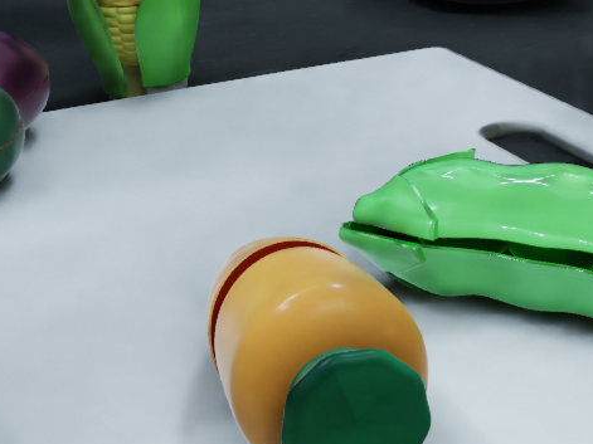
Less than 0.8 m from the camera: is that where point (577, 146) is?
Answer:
yes
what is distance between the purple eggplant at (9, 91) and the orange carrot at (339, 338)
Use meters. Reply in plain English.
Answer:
The distance of the purple eggplant at (9, 91) from the orange carrot at (339, 338) is about 0.204 m.
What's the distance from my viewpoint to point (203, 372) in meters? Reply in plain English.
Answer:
From the look of it, point (203, 372) is 0.230 m from the camera.
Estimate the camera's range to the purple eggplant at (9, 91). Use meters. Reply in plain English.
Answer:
The purple eggplant at (9, 91) appears at a camera distance of 0.347 m.
